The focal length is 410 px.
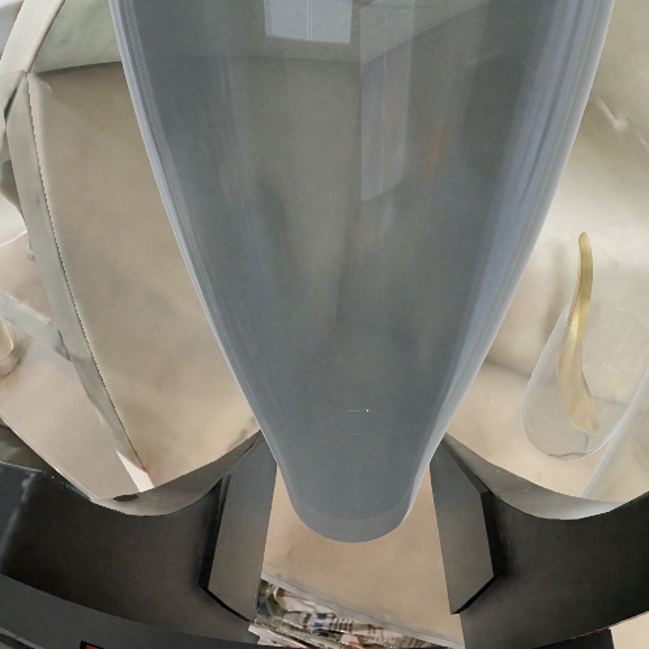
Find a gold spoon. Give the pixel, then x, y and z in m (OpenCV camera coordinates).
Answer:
(581,294), at (0.134, -0.017, 0.184)

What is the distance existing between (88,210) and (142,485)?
124mm

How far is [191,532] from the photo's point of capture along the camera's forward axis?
0.070m

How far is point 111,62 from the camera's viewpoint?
81 mm

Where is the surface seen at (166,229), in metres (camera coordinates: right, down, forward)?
(-0.053, -0.032, 0.128)

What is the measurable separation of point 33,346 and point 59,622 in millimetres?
490

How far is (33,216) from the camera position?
0.085 metres

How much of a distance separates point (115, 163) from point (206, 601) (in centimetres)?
11.2

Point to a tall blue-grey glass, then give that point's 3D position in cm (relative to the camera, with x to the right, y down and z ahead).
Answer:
(384,72), at (0.5, -2.2, 3.1)

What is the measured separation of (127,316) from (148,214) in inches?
1.30

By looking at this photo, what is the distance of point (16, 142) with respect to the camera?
2.89 inches

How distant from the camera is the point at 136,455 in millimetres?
143

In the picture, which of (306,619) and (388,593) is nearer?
(388,593)

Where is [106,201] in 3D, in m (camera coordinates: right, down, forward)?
(-0.061, -0.034, 0.100)

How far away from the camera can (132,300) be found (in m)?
0.123

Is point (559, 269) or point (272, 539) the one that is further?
point (559, 269)

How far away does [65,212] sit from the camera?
88 millimetres

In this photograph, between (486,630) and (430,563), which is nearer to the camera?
(486,630)

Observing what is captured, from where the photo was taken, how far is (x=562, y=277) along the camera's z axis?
0.244m
